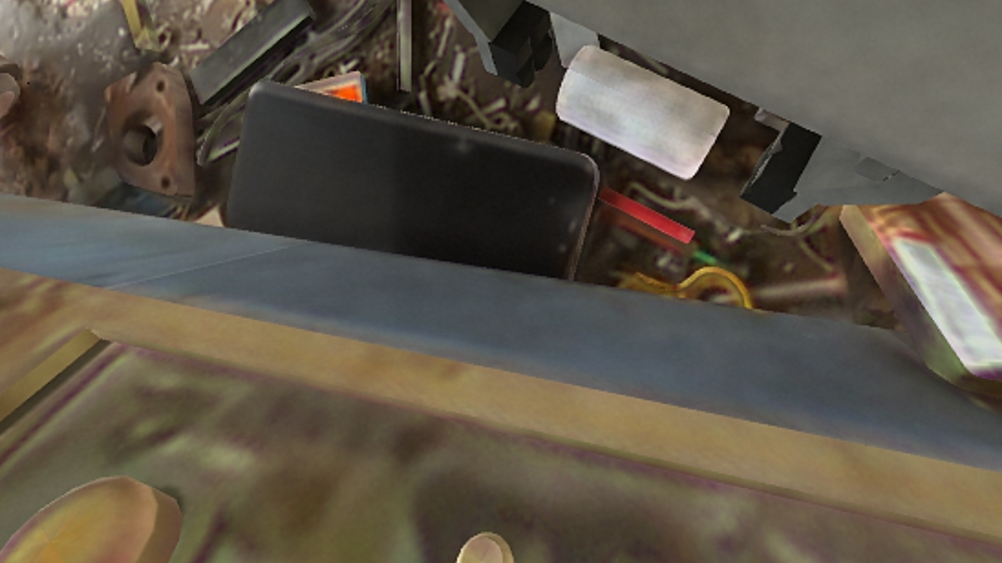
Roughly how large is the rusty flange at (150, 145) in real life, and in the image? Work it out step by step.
Actual span ≈ 6.0 cm
Opposite edges: (145, 67), (154, 191)
Span in pixels = sqrt((154 - 145)^2 + (191 - 67)^2) = 124 px
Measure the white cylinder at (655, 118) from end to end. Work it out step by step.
Actual span ≈ 5.5 cm
Opposite edges: (565, 75), (710, 145)
Span in pixels = sqrt((710 - 565)^2 + (145 - 75)^2) = 161 px
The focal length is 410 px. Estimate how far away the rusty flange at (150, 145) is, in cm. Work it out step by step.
Depth = focal length * actual span / span in pixels = 410 * 6.0 / 124 = 19.8 cm
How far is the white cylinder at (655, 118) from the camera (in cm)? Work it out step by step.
Depth = focal length * actual span / span in pixels = 410 * 5.5 / 161 = 14.0 cm
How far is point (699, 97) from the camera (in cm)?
13.8
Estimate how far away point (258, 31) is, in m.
0.193
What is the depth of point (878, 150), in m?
0.064
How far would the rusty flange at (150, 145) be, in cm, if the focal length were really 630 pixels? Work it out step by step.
Depth = focal length * actual span / span in pixels = 630 * 6.0 / 124 = 30.5 cm
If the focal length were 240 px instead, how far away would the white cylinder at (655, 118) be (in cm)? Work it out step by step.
Depth = focal length * actual span / span in pixels = 240 * 5.5 / 161 = 8.2 cm
